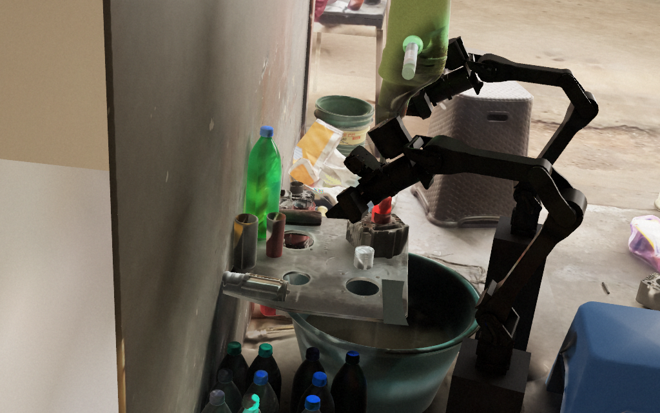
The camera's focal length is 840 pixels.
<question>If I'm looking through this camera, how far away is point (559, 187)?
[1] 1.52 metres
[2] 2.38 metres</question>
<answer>1</answer>
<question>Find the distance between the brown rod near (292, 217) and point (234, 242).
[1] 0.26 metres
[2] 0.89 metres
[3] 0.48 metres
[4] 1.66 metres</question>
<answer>1</answer>
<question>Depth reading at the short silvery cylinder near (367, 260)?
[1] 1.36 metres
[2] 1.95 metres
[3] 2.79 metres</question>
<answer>2</answer>
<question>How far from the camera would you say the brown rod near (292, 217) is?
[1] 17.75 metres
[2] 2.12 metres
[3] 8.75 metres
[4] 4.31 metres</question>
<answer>2</answer>
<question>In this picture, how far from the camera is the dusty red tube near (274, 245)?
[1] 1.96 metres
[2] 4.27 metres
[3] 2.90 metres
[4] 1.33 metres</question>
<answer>1</answer>
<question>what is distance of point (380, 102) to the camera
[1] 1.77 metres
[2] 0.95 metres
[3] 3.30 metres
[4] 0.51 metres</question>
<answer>1</answer>
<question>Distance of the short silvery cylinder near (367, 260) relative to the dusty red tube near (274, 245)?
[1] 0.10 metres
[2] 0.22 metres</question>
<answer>2</answer>
